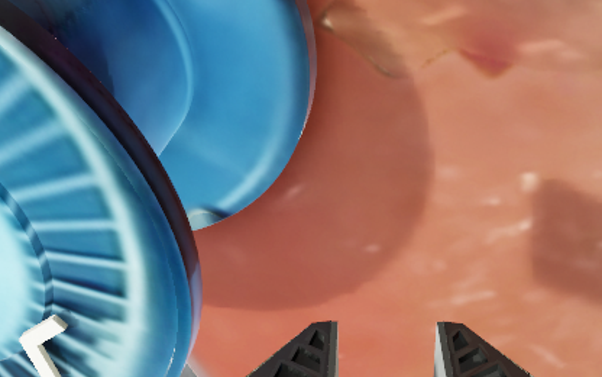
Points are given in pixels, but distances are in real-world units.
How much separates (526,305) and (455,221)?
0.133 feet

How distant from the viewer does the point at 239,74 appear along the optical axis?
220mm

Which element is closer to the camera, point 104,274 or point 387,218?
point 104,274

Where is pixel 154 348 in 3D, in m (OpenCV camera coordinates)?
(-0.030, 0.033, 0.164)

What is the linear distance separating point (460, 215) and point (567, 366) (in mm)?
73

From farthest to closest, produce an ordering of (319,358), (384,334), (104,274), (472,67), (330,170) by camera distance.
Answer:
(384,334) → (330,170) → (472,67) → (104,274) → (319,358)

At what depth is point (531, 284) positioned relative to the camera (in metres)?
0.252

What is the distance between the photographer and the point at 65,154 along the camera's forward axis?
0.139m

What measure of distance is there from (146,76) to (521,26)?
0.095 meters

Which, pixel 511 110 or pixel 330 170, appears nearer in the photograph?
pixel 511 110

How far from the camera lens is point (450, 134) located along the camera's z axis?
0.228 meters

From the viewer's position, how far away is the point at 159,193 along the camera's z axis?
139 mm

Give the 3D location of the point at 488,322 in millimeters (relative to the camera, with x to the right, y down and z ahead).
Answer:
(63, 45, 266)

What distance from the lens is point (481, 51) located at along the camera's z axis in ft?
0.693

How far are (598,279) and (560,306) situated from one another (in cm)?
1.7

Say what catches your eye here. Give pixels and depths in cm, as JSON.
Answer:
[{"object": "bent white scrap", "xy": [42, 334], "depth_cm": 16.3}]

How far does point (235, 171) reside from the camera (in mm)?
240

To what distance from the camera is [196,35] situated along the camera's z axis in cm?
21.7
